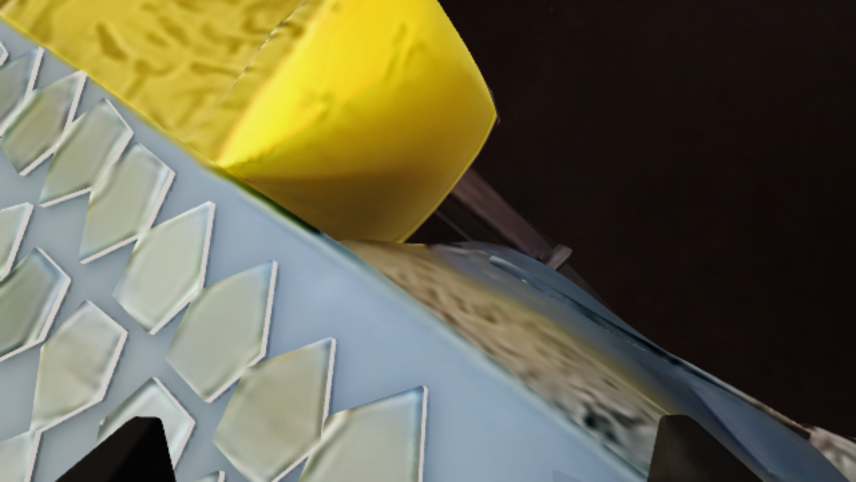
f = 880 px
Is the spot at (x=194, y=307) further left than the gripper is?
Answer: yes
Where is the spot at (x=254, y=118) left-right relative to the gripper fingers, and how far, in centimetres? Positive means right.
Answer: -7.2
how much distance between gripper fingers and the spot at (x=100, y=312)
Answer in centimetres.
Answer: 30.3
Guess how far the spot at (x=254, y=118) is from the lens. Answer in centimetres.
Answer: 37.5
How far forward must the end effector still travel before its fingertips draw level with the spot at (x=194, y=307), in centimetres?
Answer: 20.6
